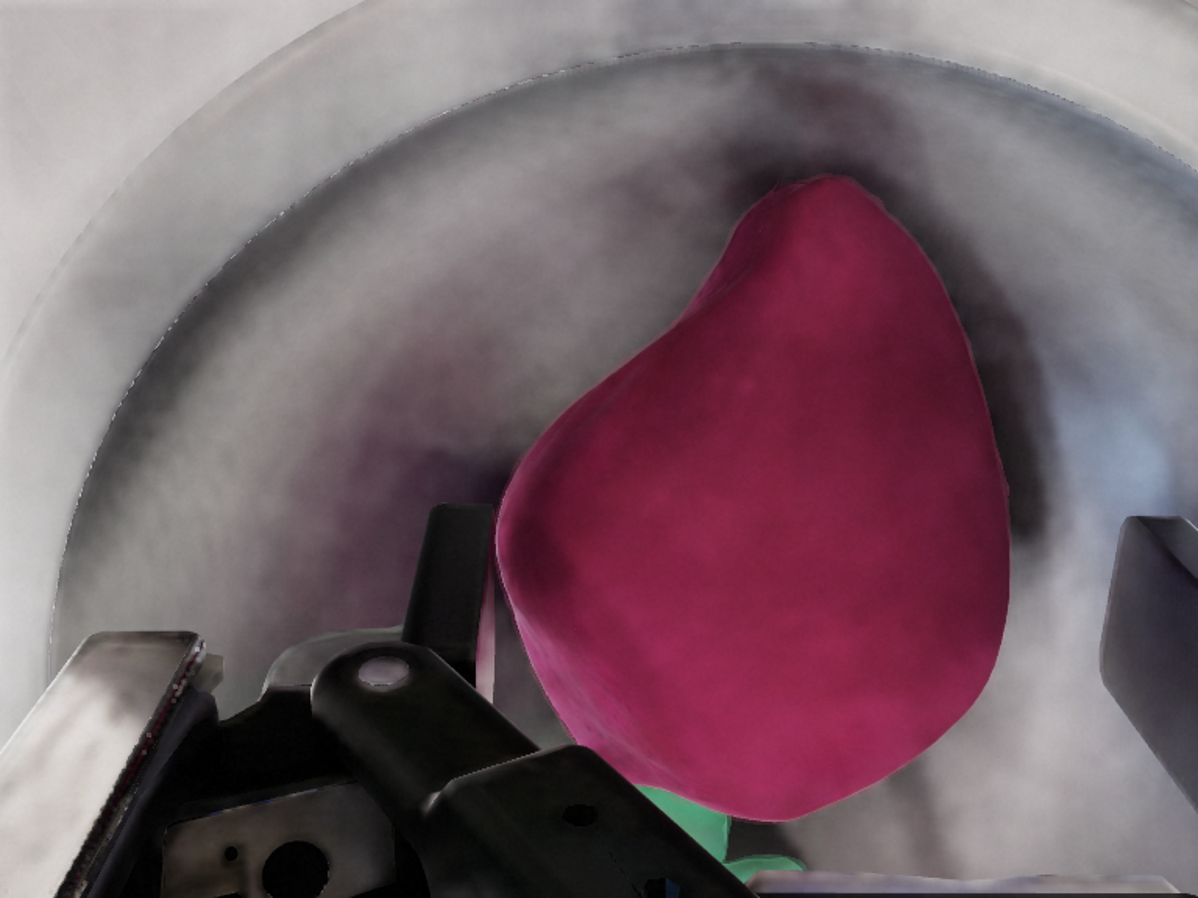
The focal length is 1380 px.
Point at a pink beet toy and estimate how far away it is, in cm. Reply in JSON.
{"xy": [790, 566], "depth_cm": 15.6}
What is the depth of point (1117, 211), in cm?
14.8
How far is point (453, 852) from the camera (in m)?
0.093
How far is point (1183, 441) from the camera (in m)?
0.169
